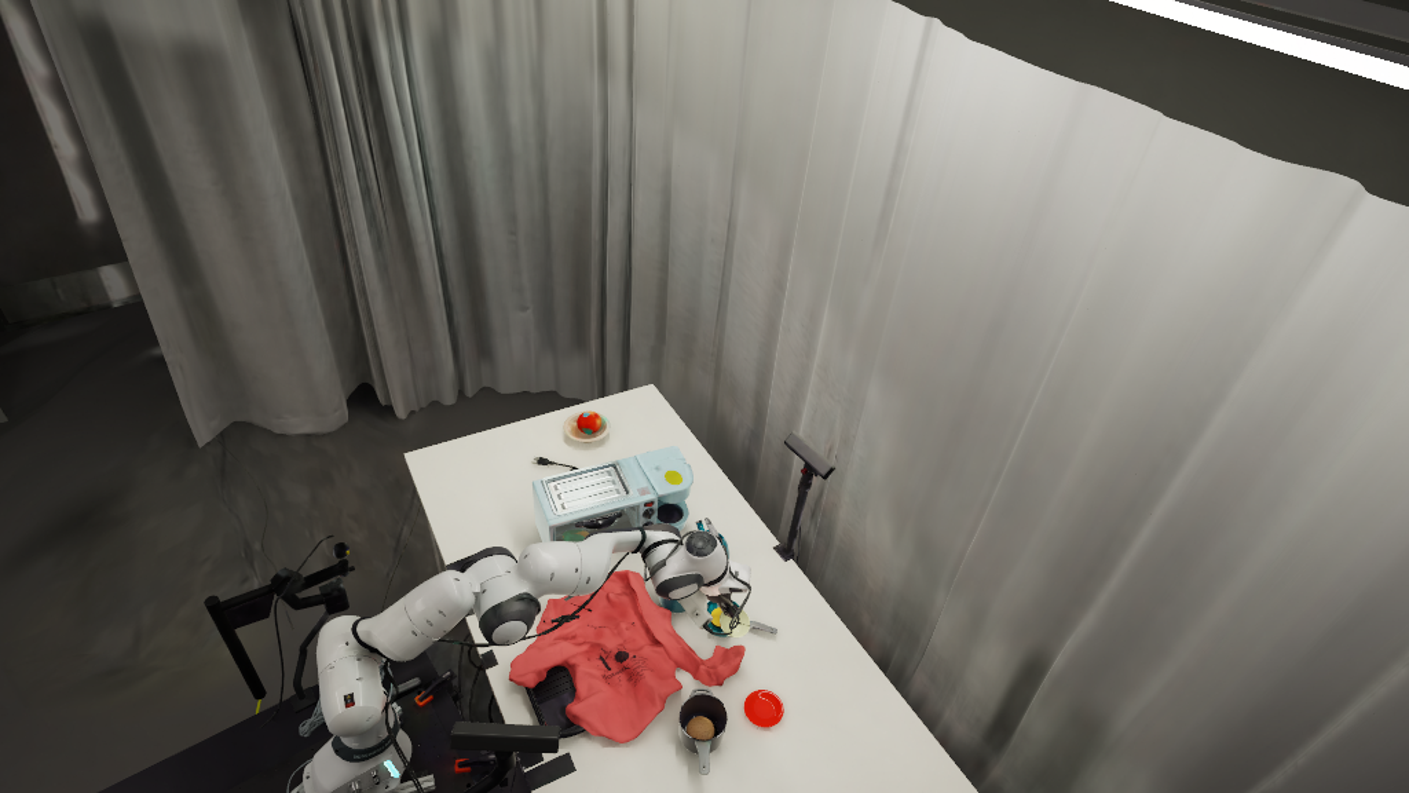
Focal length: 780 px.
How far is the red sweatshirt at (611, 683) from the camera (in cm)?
210.2
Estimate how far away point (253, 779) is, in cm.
174.6
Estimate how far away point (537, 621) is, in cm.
211.0
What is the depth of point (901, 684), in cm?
218.4
